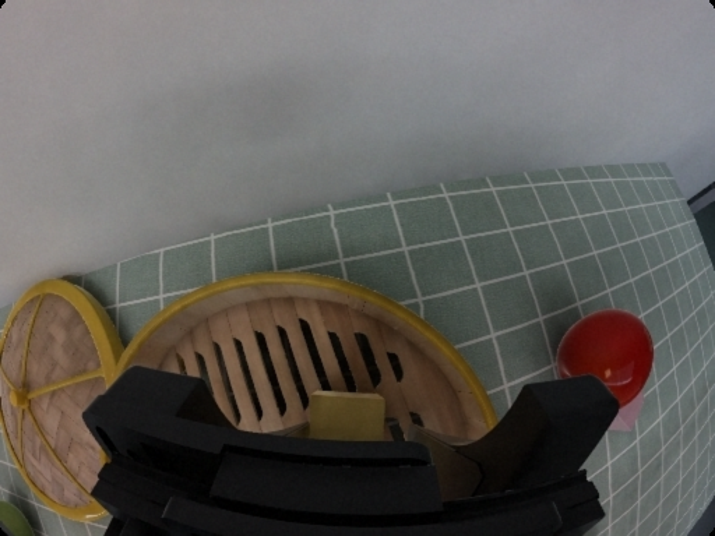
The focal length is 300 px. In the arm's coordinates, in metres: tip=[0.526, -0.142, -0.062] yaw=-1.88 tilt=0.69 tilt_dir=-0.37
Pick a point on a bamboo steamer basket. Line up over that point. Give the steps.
Bamboo steamer basket: pixel (260, 306)
Going straight down, the gripper lands at: (359, 427)
Offset right in the image ≈ -0.061 m
Offset up in the image ≈ 0.067 m
Image right, in the arm's axes = (cos(yaw), sin(yaw)) = (cos(-1.88), sin(-1.88)) = (-0.304, -0.953)
Image up, in the arm's axes = (-sin(yaw), cos(yaw)) = (0.953, -0.304)
Move = offset right * image right + offset up * image up = -0.061 * (-0.304, -0.953) + 0.067 * (0.953, -0.304) = (0.082, 0.038) m
Target = tip + move = (0.526, -0.142) + (0.082, 0.038) = (0.608, -0.104) m
Distance to move = sqrt(0.082^2 + 0.038^2) = 0.090 m
Lined up already (within 0.02 m)? 0.090 >= 0.02, so no
